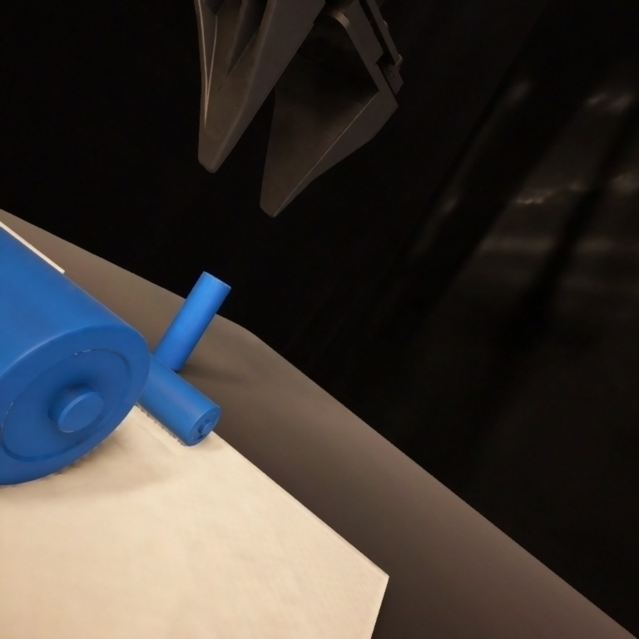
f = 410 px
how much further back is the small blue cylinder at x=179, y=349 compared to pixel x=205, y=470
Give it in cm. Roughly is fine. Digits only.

8

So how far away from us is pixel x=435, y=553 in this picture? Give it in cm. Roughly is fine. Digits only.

18

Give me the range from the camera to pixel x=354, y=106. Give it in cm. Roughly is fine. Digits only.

20

